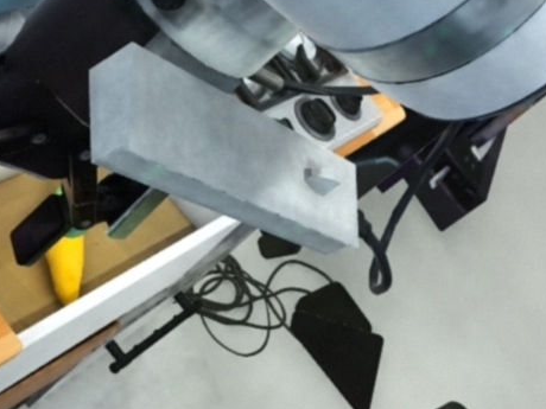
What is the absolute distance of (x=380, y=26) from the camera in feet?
0.815

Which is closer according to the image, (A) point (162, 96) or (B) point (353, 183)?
(A) point (162, 96)

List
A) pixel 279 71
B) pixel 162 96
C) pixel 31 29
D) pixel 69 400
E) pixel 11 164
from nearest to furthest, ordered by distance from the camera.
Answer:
pixel 162 96, pixel 31 29, pixel 11 164, pixel 279 71, pixel 69 400

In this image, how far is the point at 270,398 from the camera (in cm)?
161.2

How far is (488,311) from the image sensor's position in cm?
222.5

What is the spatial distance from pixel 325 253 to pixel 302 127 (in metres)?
0.662

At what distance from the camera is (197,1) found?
336mm

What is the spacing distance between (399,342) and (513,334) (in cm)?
43.9

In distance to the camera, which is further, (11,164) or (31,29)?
(11,164)

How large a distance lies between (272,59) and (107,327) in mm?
362

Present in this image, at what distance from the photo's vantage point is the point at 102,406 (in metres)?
1.387

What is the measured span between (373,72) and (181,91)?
2.77 inches

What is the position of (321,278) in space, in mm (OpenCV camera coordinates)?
(98, 150, 1888)

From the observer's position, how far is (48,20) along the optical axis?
14.40 inches

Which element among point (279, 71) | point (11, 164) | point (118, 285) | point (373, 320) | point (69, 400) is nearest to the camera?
point (11, 164)

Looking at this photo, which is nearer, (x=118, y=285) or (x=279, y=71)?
(x=118, y=285)

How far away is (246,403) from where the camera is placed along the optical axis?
157.1 centimetres

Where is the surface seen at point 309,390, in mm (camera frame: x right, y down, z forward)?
(66, 340, 1685)

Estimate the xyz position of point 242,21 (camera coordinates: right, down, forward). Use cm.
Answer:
(-1.1, -6.7, 34.2)

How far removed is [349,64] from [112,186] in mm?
224

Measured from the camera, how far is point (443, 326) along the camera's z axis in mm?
2069

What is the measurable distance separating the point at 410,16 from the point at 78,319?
567 millimetres

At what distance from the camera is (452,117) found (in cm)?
28.9
